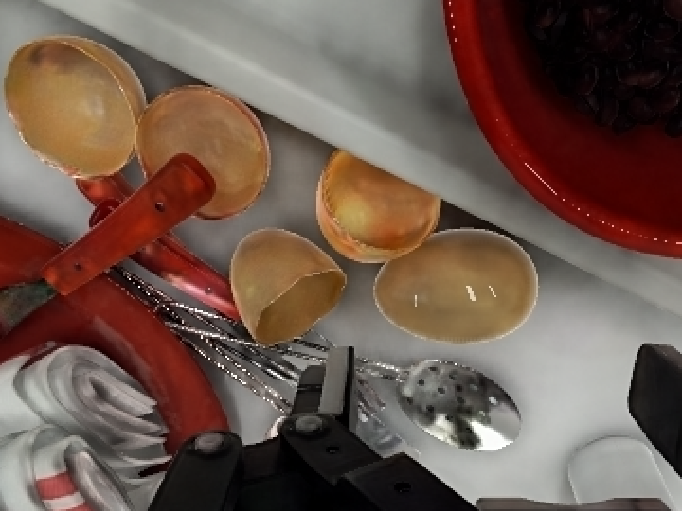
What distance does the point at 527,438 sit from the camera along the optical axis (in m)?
0.285

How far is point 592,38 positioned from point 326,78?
81 mm

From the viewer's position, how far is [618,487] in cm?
25.1

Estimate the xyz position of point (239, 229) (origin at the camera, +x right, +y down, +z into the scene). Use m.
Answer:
(-0.043, -0.008, 0.251)

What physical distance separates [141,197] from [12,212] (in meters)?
0.097

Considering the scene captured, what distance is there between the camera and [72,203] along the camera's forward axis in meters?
0.254

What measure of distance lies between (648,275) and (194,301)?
191 millimetres

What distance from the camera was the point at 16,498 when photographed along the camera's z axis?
230 millimetres

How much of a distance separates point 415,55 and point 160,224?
10.5 cm

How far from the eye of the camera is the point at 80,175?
215 millimetres

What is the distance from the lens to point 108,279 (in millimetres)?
240

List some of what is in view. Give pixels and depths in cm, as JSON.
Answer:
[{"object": "eggshell", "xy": [105, 105], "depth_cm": 23.1}, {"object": "light brown egg", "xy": [448, 273], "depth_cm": 20.4}]

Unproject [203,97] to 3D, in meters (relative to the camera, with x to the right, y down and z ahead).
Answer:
(-0.048, -0.053, 0.217)

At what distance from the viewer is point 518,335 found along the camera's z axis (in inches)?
10.19

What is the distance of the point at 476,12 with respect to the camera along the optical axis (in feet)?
0.498
